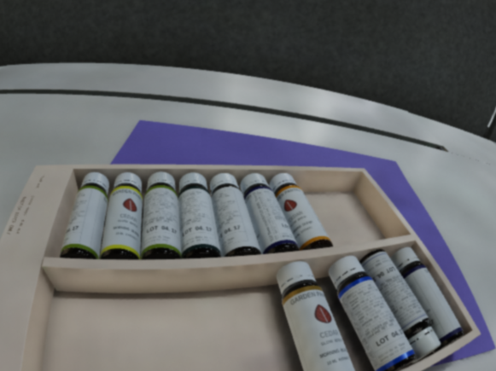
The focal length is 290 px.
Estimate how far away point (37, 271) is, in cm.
12.4
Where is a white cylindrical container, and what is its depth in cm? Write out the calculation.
Position in the image: (165, 217)
Endpoints: (143, 216), (178, 215)
Size in pixels = √((178 - 143)² + (216 - 215)²) = 35 px
Real size ≈ 2.2 cm
Depth = focal length × real size / size in pixels = 290 × 2.2 / 35 = 18.2 cm
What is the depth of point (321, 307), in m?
0.136
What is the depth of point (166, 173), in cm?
21.0
